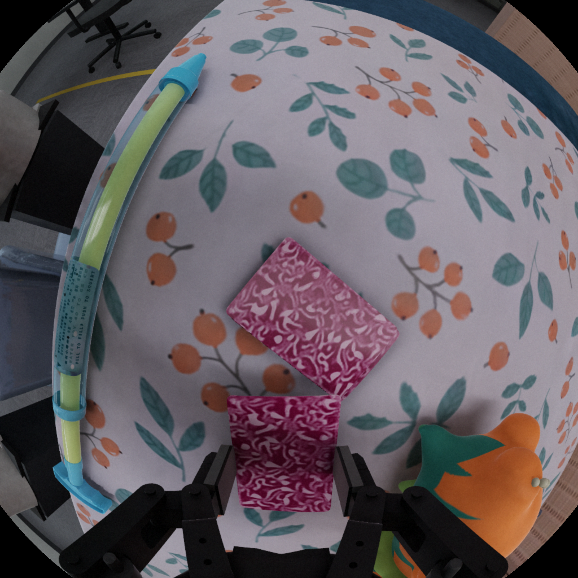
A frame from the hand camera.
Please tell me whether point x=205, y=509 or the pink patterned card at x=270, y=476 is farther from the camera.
Looks like the pink patterned card at x=270, y=476.
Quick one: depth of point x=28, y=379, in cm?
Roughly 22.1 cm from the viewpoint.
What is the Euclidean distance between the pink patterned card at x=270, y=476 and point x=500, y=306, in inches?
I get 8.1 in.
